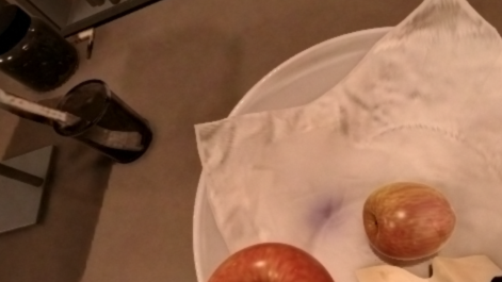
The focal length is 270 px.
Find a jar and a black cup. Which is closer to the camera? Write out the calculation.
Jar: pixel (5, 45), depth ≈ 51.7 cm
Black cup: pixel (95, 106), depth ≈ 45.1 cm
Comparison: 45.1 < 51.7
Closer: black cup
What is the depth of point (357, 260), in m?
0.292
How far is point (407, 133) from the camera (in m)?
0.266
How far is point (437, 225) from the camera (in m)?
0.226
